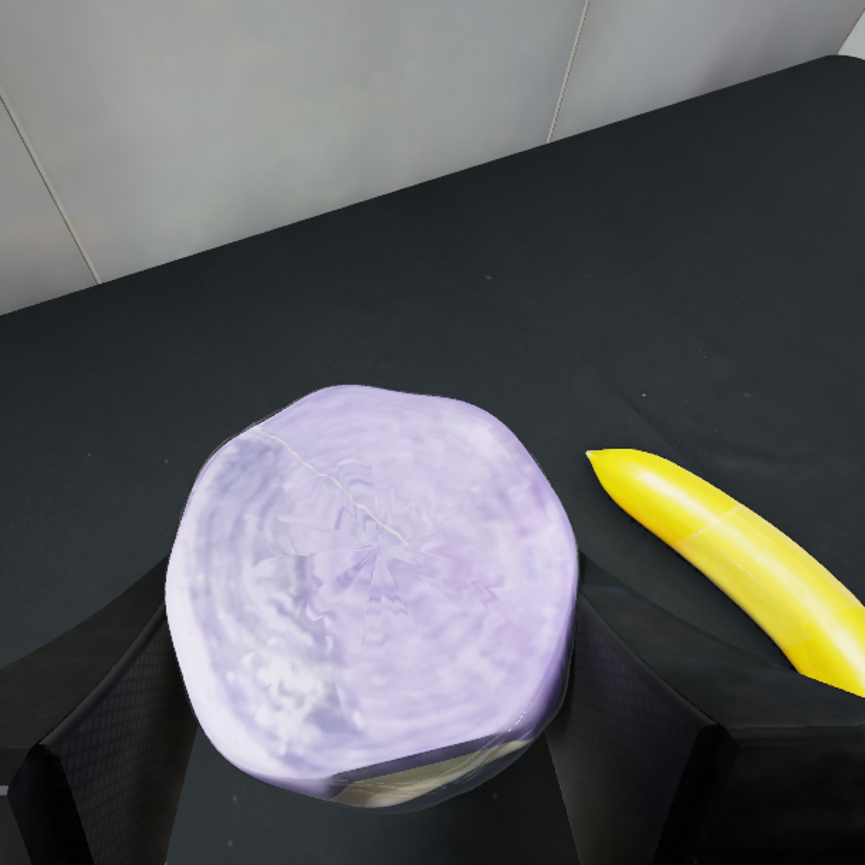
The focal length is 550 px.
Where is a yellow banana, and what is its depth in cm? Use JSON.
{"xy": [862, 652], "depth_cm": 21.1}
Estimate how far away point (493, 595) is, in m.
0.080
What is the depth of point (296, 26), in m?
0.330
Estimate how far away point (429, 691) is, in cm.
7.2
